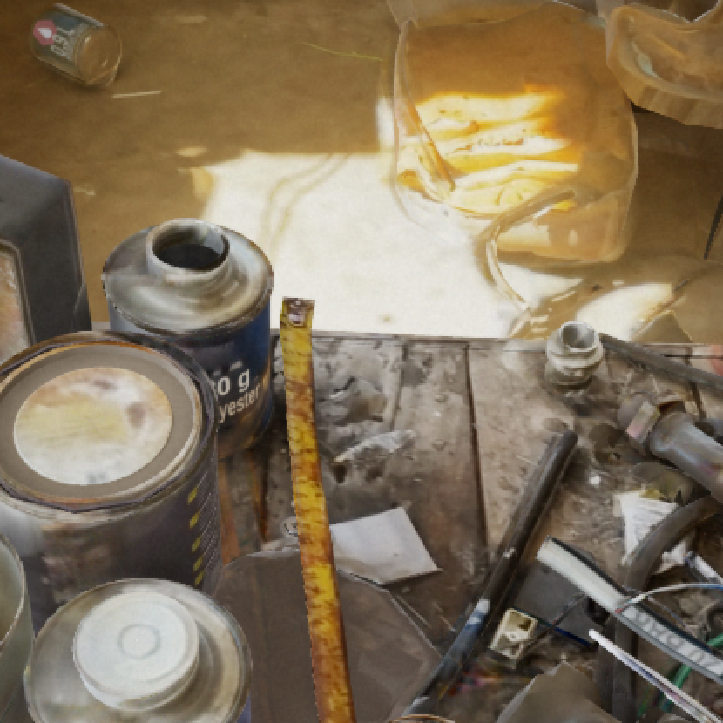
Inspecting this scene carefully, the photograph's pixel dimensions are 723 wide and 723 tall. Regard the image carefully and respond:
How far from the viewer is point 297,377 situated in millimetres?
722

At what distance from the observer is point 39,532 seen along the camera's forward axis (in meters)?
0.505

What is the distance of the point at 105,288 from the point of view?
642mm

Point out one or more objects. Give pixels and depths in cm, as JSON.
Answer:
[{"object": "small fitting", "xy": [570, 351], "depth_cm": 72.7}, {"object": "rubber hose", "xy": [638, 574], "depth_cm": 64.3}]

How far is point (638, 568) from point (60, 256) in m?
0.325

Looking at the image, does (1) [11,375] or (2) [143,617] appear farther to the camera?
(1) [11,375]

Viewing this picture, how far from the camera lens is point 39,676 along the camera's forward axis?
483 millimetres

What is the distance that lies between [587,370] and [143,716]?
35.7 centimetres

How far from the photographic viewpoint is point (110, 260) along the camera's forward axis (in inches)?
25.95

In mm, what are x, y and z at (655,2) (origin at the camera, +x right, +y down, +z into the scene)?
(516, -629, 2304)

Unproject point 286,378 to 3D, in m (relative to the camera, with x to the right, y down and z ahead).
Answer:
(-0.042, 0.010, 0.719)

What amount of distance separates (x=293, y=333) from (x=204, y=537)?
213mm

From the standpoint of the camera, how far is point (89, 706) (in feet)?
1.536

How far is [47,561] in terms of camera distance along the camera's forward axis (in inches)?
20.42

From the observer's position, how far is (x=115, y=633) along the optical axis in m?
0.475

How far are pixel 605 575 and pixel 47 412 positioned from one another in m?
0.251

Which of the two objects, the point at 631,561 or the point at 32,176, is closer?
the point at 32,176

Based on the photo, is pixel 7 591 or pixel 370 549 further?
pixel 370 549
